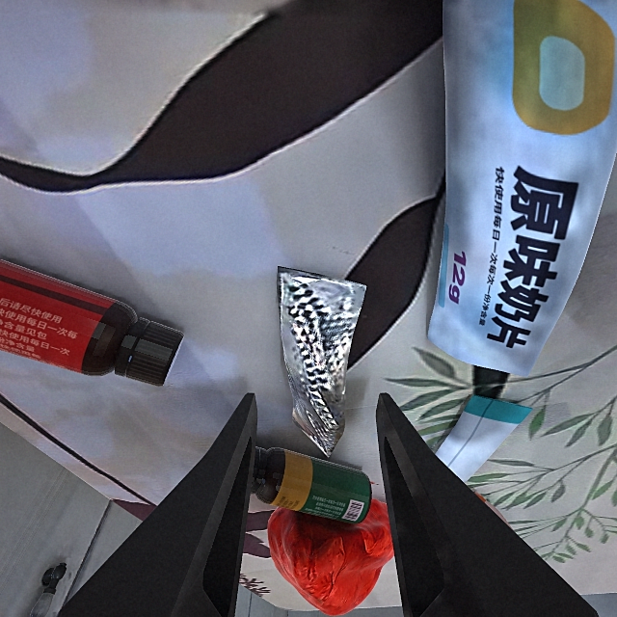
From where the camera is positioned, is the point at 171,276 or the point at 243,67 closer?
the point at 243,67

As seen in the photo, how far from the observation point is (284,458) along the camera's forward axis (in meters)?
0.16

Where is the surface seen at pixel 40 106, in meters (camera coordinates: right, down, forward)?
(-0.065, -0.049, 0.082)

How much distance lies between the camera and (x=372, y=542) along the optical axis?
168mm

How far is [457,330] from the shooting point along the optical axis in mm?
107

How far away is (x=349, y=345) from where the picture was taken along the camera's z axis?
0.379 feet

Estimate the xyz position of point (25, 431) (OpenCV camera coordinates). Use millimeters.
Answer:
(-139, 60, 165)

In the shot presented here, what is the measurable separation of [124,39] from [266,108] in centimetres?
3.3

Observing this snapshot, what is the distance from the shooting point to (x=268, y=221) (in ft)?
0.33

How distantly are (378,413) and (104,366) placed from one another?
9.4 cm

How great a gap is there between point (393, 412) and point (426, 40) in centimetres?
10.0

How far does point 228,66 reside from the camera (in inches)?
3.01

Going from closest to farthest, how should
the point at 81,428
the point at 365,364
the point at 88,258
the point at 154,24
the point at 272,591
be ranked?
the point at 154,24, the point at 88,258, the point at 365,364, the point at 81,428, the point at 272,591

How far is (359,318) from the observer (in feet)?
0.40

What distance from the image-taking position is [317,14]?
0.07 metres

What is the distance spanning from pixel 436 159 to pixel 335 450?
141mm

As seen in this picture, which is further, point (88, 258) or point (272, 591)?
point (272, 591)
